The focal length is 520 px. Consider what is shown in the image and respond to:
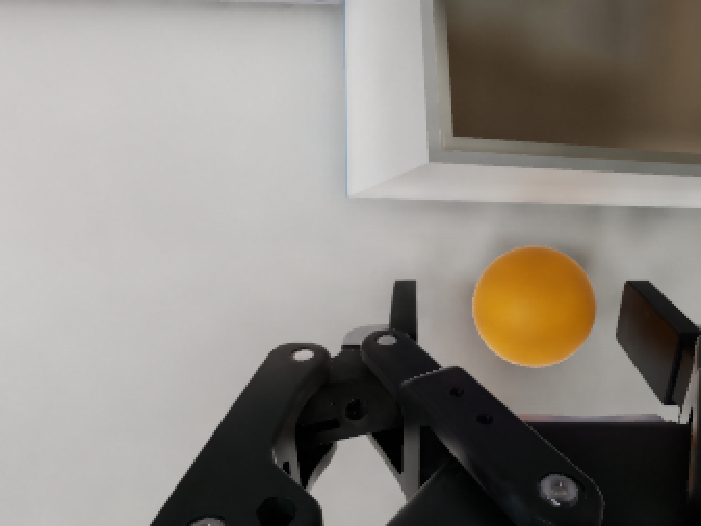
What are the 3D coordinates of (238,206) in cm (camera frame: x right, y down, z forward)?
(-3.3, -1.7, 17.9)

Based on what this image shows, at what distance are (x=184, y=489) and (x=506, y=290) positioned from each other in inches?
4.12

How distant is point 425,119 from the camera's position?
6.0cm

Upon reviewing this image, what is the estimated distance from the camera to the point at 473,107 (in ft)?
0.58

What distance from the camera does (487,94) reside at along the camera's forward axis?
17.8 cm

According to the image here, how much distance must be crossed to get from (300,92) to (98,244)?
0.08 m

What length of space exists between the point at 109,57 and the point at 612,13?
169 mm

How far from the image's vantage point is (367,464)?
18.4 cm

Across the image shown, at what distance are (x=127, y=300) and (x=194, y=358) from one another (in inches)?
1.09

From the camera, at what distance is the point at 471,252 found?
183 mm

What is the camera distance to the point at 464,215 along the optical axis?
7.19 inches

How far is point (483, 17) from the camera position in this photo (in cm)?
17.7

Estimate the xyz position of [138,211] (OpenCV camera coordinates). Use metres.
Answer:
(-0.063, -0.015, 0.177)

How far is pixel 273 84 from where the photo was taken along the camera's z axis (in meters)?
0.18
